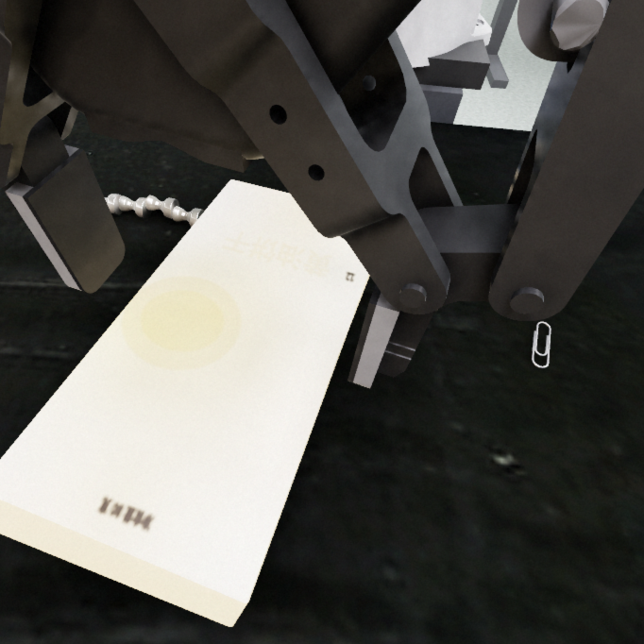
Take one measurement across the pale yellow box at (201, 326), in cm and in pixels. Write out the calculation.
Physical size ≈ 14.7 cm
Edge pixels: (101, 574), (259, 186)
Size in the image = √((259 − 101)² + (574 − 186)²) = 419 px
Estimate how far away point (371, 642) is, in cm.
13.0
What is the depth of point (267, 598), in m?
0.135
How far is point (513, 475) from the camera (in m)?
0.161
